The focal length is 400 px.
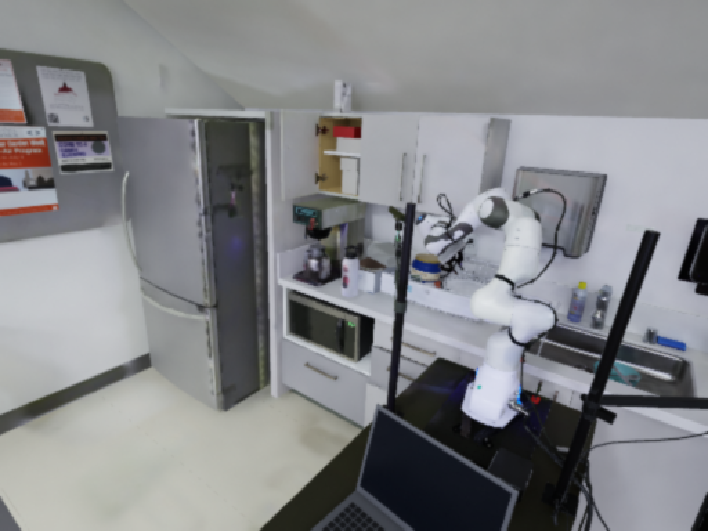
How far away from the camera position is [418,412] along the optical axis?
4.493ft

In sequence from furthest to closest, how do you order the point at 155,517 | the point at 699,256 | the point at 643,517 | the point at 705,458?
the point at 155,517
the point at 699,256
the point at 643,517
the point at 705,458

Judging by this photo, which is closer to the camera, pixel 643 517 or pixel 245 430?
pixel 643 517

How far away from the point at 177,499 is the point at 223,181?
5.181 ft

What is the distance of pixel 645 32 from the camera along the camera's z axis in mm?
1341

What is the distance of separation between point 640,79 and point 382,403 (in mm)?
1800

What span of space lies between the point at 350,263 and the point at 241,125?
0.93 metres

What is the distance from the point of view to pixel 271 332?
8.197 feet

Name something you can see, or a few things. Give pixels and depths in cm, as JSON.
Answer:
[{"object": "wide drawer", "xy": [351, 386], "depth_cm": 226.4}, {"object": "wall cupboard door", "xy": [400, 138], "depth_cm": 203.2}, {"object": "microwave door", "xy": [327, 327], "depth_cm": 231.1}]

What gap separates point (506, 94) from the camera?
1.88 m

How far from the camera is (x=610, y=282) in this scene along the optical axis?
192.9 cm

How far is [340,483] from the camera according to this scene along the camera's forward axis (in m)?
1.09

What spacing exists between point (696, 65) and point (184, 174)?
215.4cm

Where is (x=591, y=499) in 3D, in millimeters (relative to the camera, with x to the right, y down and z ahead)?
(633, 626, 1078)

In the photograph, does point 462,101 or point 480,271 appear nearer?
point 462,101

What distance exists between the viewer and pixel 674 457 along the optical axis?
4.622 feet

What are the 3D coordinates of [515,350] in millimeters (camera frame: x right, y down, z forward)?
(504, 266, 1264)

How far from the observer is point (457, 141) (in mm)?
1867
